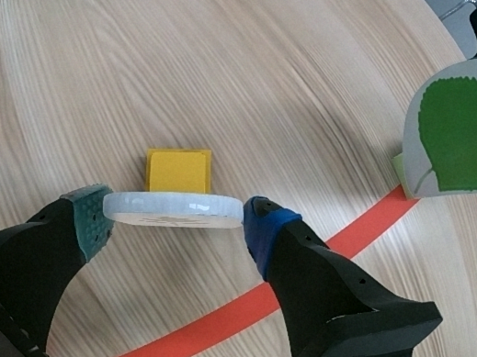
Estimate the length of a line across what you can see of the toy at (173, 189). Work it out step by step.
True size: about 3.8 cm
Edges: (172, 226), (175, 148)
Size in pixels = sqrt((175 - 172)^2 + (226 - 148)^2) = 78 px
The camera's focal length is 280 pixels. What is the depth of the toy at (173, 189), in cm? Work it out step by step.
Depth = focal length * true size / size in pixels = 280 * 3.8 / 78 = 13.6 cm
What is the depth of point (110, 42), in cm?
16.7
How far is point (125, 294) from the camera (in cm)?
15.0
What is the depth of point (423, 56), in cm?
17.6
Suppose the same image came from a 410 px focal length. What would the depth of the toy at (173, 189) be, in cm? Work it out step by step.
Depth = focal length * true size / size in pixels = 410 * 3.8 / 78 = 20.0 cm
